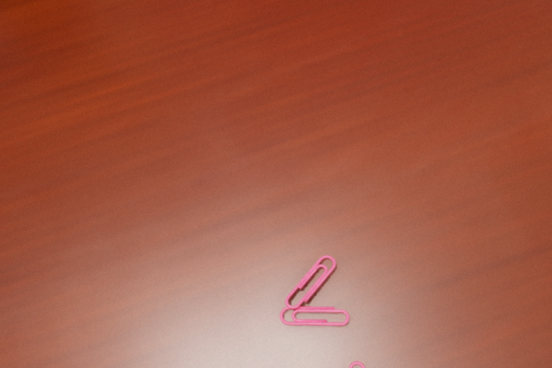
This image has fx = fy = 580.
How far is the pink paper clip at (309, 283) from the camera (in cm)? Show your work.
Actual size ~ 2.8 cm
Edges: (288, 308), (332, 257)
Size in the image = sqrt((332 - 288)**2 + (308 - 257)**2) = 67 px
Distance = focal length * actual size / size in the image = 580 * 2.8 / 67 = 24.2 cm
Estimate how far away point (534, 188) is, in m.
0.25
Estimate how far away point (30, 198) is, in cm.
25.3
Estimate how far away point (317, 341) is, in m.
0.23
